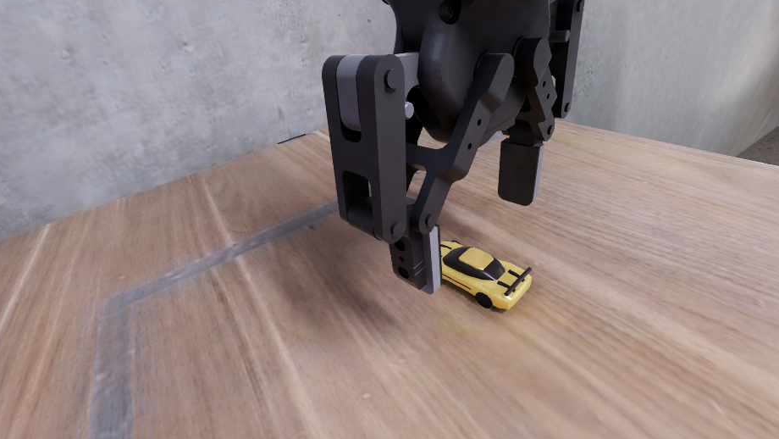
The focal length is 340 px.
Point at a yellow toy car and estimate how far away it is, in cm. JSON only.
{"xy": [501, 280], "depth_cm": 19.7}
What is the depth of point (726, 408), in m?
0.141
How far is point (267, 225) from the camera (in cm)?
31.5
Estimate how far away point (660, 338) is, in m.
0.170
